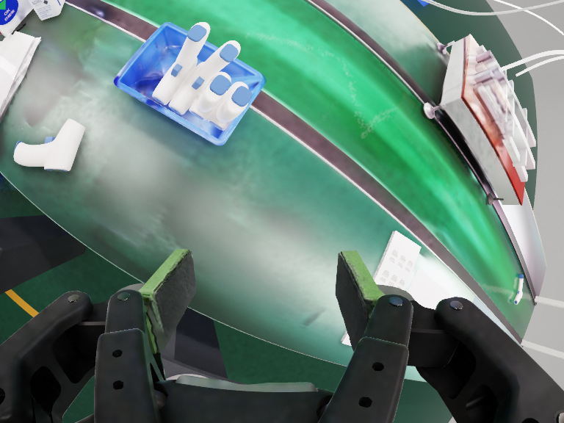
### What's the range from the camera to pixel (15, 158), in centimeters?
approximately 25.5 centimeters

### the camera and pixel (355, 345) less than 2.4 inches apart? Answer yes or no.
no

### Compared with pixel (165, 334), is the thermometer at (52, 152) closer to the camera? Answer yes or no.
no

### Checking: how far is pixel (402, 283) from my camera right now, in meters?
approximately 0.540 meters

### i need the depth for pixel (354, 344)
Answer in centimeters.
approximately 7.7 centimeters

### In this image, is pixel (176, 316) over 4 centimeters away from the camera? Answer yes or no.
yes

